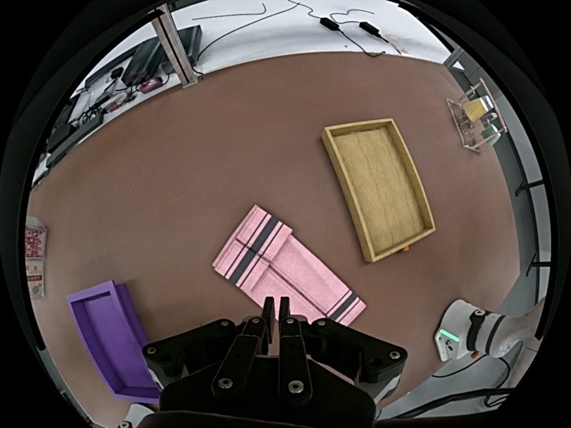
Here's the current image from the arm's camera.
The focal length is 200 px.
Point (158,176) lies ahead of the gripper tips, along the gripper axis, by 261 millimeters.
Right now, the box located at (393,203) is 413 millimeters from the gripper tips.
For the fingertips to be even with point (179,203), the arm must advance 257 millimeters.
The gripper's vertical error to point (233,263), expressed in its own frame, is 21 millimeters down.
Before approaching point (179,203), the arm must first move 244 millimeters left and 103 millimeters up.
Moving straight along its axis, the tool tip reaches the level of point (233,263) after 225 millimeters.
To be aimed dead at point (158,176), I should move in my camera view up.
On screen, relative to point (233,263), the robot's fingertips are lower.
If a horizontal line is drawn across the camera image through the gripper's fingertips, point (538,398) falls below it.
